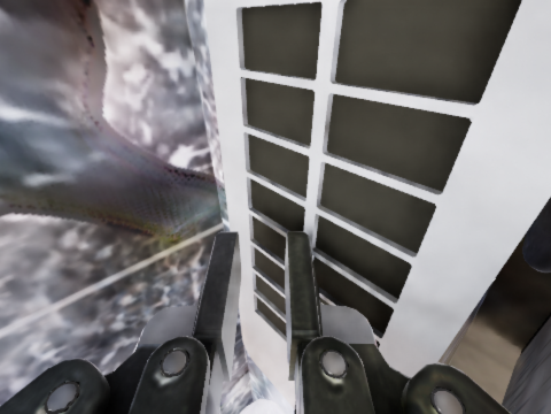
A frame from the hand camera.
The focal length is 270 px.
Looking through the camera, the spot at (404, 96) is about 5.2 centimeters away.
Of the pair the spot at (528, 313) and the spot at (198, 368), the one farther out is the spot at (528, 313).
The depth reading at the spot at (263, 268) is 12.8 centimeters.
